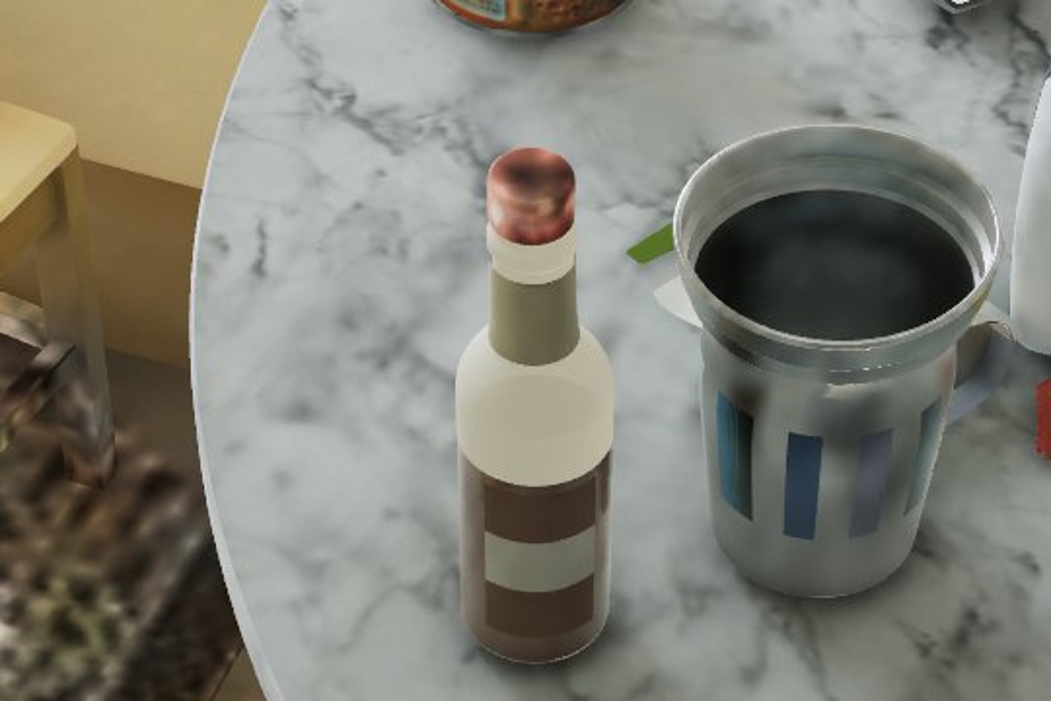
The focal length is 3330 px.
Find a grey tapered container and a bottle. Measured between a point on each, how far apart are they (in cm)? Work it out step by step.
Grey tapered container: pixel (863, 215), depth ≈ 100.3 cm
Bottle: pixel (530, 407), depth ≈ 92.5 cm
Gap in the image plane ≈ 11.3 cm
Depth gap = 100.3 − 92.5 = 7.8 cm
Straight-line distance = √(gap in the image plane² + depth gap²) = √(11.3² + 7.8²) = 13.7 cm
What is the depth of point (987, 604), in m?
1.021
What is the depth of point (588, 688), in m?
0.994
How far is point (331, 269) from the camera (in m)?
1.123
